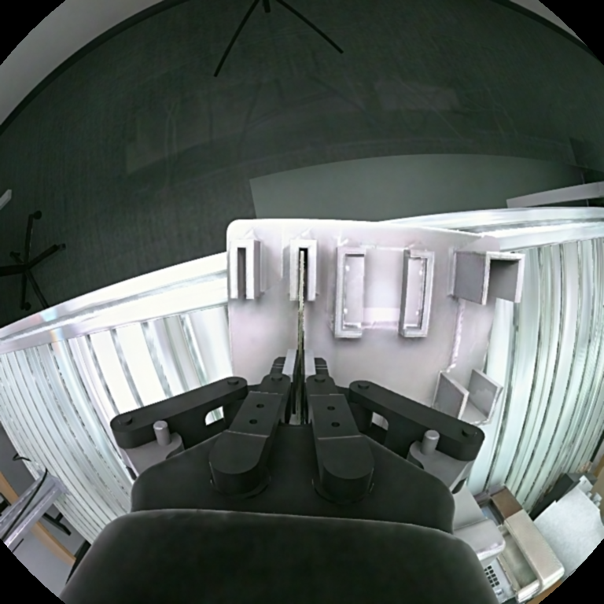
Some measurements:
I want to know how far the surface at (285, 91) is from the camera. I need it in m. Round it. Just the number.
0.87

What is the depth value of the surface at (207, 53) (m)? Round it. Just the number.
0.82

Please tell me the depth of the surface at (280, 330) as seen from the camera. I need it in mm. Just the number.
182

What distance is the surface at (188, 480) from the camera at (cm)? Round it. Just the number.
5

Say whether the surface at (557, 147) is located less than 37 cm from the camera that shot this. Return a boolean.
False

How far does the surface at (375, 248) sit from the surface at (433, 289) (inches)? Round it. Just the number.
2

